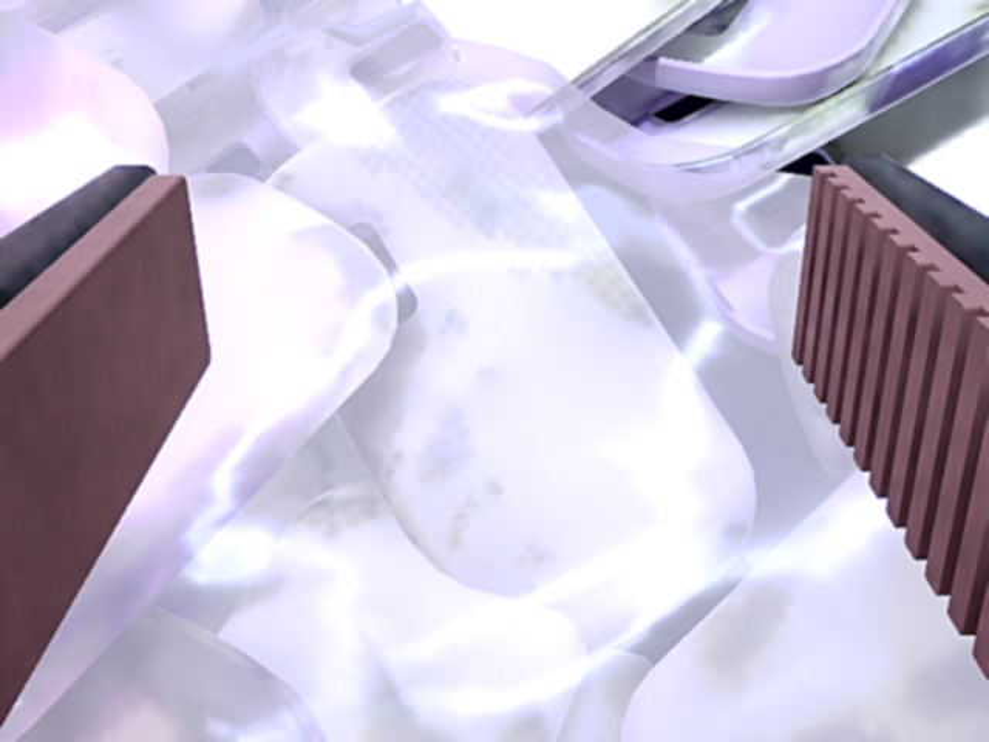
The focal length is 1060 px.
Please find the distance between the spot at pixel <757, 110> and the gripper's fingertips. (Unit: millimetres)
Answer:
86 millimeters
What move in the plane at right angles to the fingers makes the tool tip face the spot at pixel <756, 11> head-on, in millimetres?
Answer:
right by 46 millimeters, up by 12 millimeters
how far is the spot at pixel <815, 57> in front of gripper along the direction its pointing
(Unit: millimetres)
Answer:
78 millimeters
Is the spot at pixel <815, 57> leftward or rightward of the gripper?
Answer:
right
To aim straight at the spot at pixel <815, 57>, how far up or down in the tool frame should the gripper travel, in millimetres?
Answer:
up by 7 millimeters
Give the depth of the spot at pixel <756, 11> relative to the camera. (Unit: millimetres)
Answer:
187 millimeters
